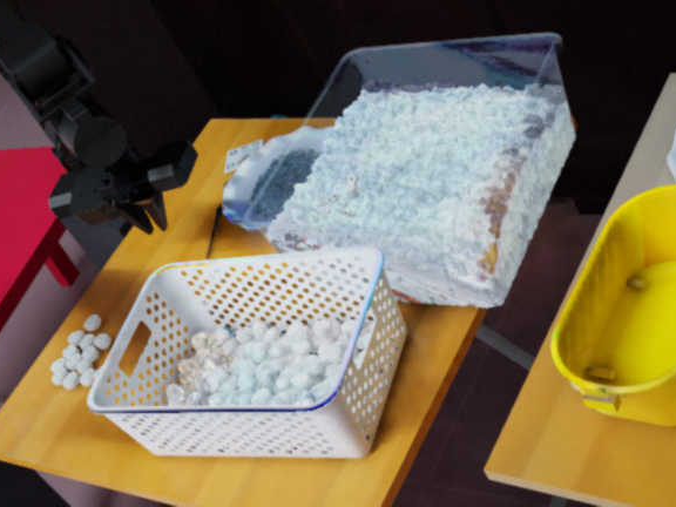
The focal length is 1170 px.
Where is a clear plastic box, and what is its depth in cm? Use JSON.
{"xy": [467, 272], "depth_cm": 119.1}
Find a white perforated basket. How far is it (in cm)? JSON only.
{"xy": [339, 423], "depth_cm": 111.4}
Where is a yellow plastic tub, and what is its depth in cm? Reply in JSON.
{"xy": [650, 318], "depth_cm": 111.6}
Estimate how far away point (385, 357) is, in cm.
120.2
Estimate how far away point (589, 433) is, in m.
1.071
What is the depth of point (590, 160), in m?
1.898
